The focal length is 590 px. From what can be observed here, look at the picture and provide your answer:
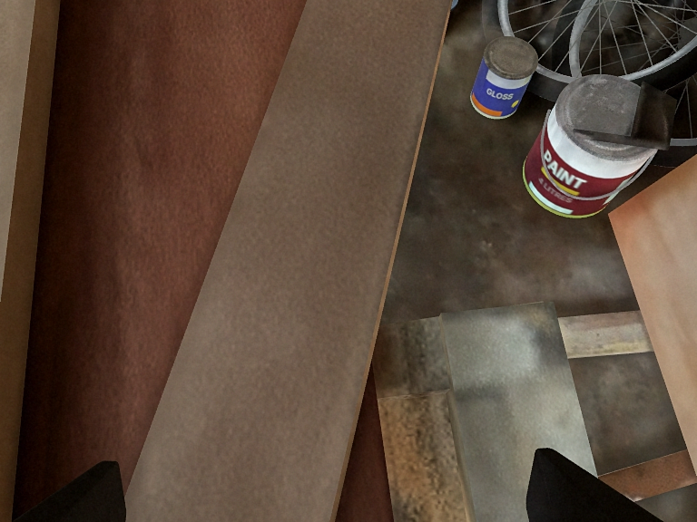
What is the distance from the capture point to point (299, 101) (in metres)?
0.19

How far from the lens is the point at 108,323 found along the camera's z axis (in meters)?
0.18

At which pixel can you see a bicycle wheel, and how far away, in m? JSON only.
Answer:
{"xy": [494, 21], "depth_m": 1.180}

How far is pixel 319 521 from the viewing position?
14.2 centimetres

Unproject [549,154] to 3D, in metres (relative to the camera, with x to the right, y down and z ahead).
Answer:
(0.328, -0.174, 0.970)

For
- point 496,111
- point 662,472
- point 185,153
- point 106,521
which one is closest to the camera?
point 106,521

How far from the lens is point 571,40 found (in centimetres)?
114.6

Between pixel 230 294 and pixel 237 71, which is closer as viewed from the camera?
pixel 230 294

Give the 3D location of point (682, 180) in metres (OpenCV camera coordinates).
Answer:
(0.504, -0.121, 0.899)

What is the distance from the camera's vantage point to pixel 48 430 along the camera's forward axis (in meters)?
0.17

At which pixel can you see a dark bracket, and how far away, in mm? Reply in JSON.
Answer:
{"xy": [654, 134], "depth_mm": 911}

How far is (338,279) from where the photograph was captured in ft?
0.55

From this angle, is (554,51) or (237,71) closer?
(237,71)

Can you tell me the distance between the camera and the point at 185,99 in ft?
0.70

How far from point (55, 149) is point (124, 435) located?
3.98 inches

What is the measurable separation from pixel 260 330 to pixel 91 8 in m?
0.15

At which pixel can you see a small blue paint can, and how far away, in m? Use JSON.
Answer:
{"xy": [488, 101], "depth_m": 1.102}

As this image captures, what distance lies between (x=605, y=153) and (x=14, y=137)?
88.4cm

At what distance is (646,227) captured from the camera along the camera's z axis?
95.7 cm

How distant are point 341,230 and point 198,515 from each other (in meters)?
0.08
